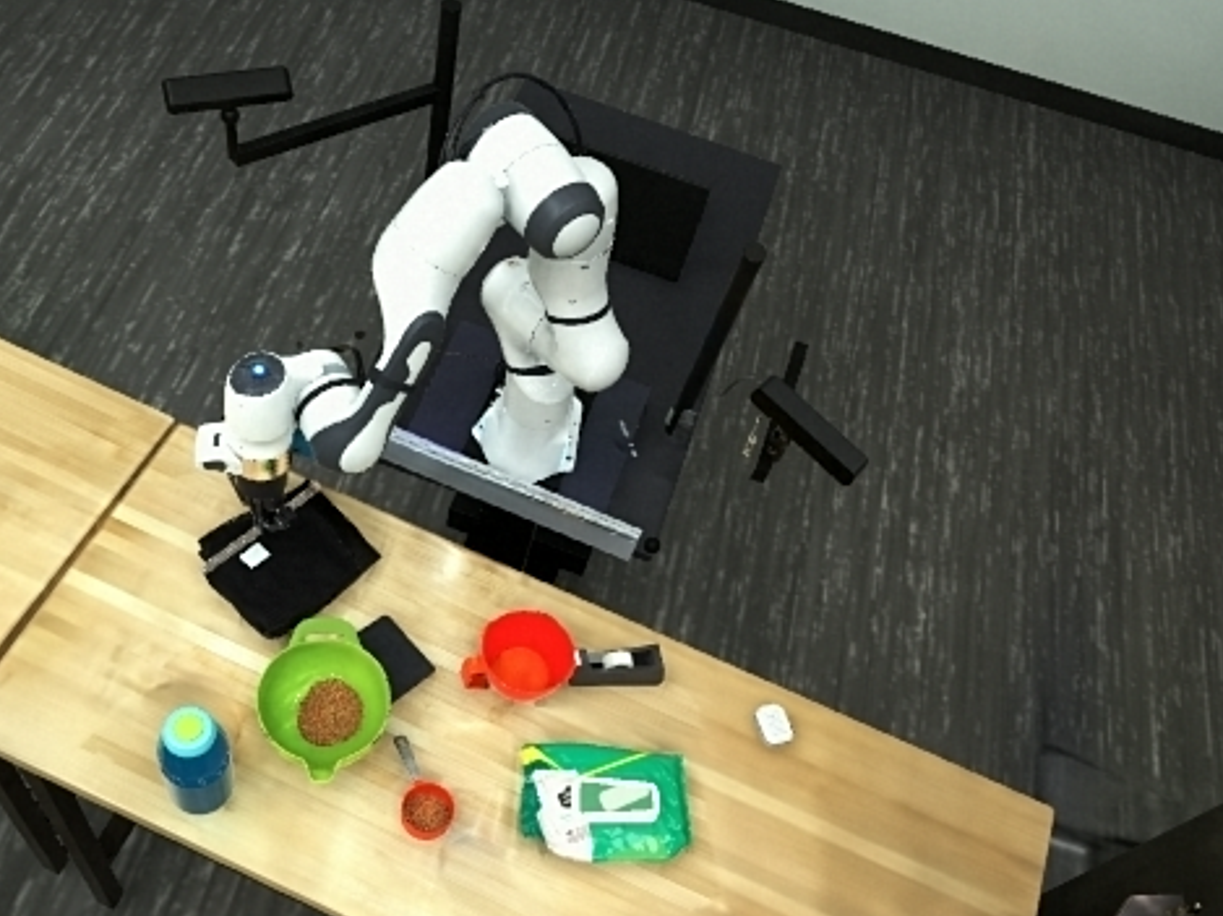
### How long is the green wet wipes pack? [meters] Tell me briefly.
I'd put the green wet wipes pack at 0.24 metres.

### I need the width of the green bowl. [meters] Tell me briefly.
Around 0.19 metres across.

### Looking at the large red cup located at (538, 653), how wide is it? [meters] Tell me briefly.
About 0.14 metres.

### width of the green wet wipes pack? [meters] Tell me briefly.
Around 0.17 metres, I'd say.

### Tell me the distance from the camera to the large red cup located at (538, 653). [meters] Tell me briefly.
The depth is 1.83 metres.

